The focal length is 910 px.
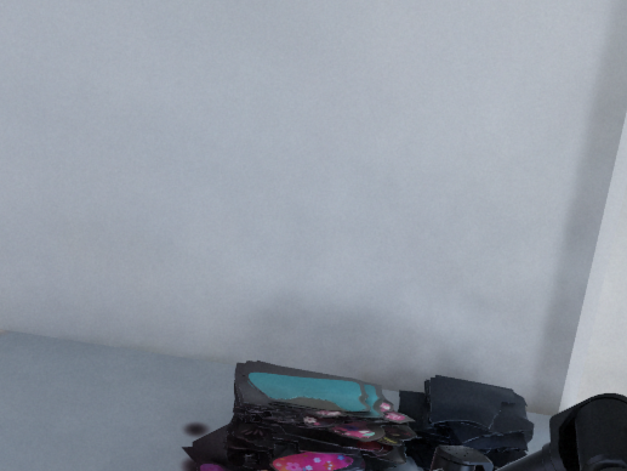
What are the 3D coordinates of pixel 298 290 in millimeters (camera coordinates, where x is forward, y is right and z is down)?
(2325, -37, 141)

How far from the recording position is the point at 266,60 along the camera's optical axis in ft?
6.978

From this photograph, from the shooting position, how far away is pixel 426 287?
7.475 ft

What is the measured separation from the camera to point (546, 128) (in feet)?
6.901

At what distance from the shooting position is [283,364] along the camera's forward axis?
2.406m

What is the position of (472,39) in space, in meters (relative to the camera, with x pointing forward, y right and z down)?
(2.054, 0.358, -0.442)

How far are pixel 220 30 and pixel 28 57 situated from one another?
0.484 metres

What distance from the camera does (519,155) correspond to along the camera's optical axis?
2.134 m

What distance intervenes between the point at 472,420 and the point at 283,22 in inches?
39.25

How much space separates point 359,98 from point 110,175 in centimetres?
65.7

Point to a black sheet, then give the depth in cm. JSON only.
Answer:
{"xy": [455, 393], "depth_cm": 214.8}

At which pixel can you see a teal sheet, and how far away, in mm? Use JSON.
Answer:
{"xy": [349, 398], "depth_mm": 2007}

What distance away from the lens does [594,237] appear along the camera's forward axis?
218.1cm

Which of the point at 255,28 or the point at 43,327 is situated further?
the point at 43,327

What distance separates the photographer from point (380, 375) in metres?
2.382

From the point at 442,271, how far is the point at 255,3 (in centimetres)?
78.9

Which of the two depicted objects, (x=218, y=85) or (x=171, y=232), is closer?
(x=218, y=85)

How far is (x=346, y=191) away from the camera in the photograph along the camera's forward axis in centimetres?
221.6

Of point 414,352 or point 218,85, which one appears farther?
point 414,352
